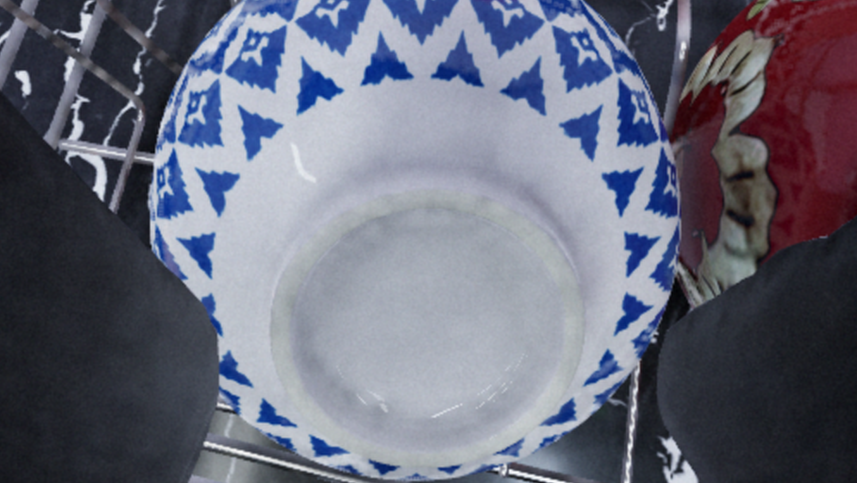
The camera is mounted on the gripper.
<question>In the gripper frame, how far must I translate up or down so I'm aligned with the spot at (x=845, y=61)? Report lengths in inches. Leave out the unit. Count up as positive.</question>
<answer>1.1</answer>
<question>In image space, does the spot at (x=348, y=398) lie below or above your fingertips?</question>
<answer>below</answer>
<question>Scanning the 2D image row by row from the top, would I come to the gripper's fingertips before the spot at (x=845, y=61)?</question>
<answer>no</answer>
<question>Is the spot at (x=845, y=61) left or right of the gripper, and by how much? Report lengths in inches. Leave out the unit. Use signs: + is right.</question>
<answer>2.6</answer>
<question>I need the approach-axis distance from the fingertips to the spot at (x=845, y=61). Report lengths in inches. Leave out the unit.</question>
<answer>1.2</answer>
